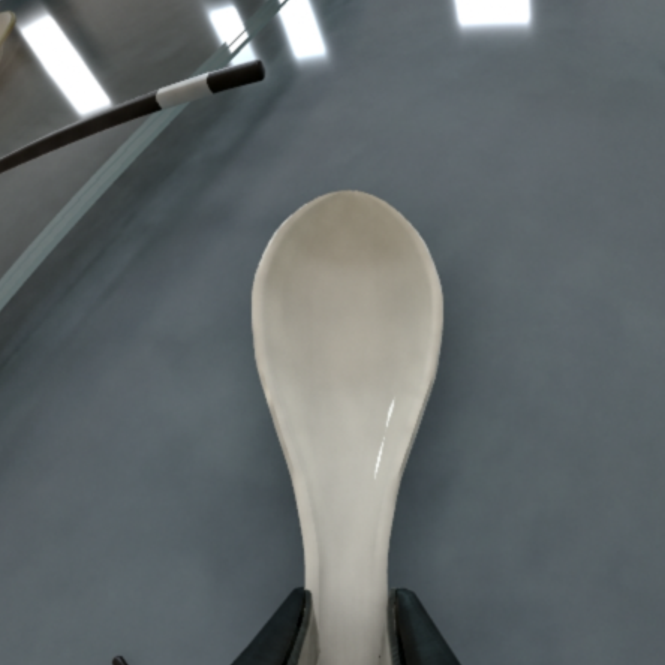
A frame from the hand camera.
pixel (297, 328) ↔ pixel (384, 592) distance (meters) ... 0.063
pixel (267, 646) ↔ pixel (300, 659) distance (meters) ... 0.005
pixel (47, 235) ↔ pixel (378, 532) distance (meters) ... 0.164
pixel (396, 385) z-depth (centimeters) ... 12.2
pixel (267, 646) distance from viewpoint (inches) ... 2.6
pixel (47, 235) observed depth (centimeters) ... 18.8
